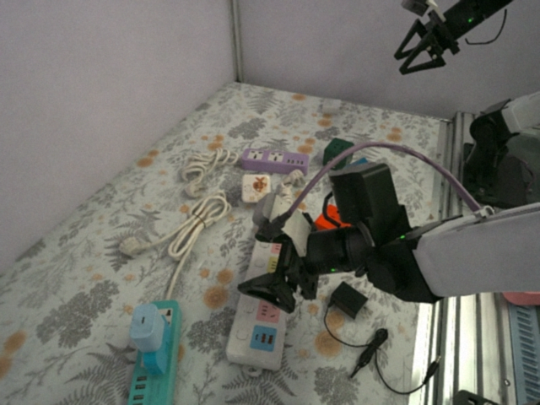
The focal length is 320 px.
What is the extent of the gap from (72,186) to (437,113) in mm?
1016

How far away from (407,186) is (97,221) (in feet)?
2.229

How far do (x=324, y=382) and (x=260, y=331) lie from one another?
0.112 meters

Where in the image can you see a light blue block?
[142, 324]

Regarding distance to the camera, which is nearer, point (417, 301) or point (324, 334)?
point (417, 301)

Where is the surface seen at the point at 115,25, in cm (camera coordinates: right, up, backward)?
(-31.6, 36.1, -66.3)

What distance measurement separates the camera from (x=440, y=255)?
258 millimetres

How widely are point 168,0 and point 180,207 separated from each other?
0.504m

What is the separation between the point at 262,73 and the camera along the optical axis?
1.161 meters

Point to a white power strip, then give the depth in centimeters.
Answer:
(256, 323), 48.1 centimeters

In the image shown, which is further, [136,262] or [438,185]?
[438,185]

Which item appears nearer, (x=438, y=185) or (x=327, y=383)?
(x=327, y=383)

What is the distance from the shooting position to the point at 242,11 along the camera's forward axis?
104.9 centimetres

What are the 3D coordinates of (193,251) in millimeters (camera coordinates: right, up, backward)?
(-145, -93, -614)

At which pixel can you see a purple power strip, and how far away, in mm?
[270,159], 765 mm

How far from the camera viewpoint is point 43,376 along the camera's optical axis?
46.0cm

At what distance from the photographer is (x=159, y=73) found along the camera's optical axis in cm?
81.7

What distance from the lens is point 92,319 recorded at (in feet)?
1.707

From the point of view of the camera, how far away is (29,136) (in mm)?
565

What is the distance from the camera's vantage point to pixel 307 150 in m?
0.844
